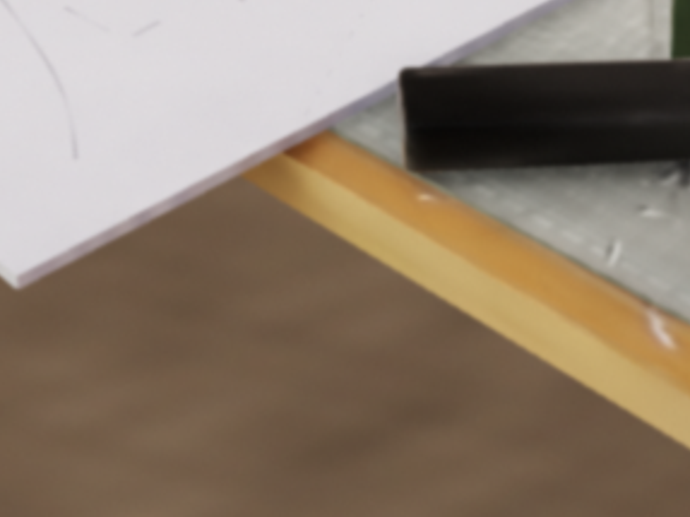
### Depth to the black craft knife @ (457,99), please. [meters]
1.48 m

### Compute the depth of the spot at (155,68) in camera coordinates. [meters]
1.51 m

### Say the depth of the spot at (566,193). [meters]
1.48 m

### Looking at this photo, what's the depth of the spot at (181,87)? [meters]
1.50 m

### The spot at (616,97) — depth? [meters]
1.48 m

### Please compute the straight-line distance between the black craft knife @ (457,99) and the spot at (78,203). [meters]
0.11 m

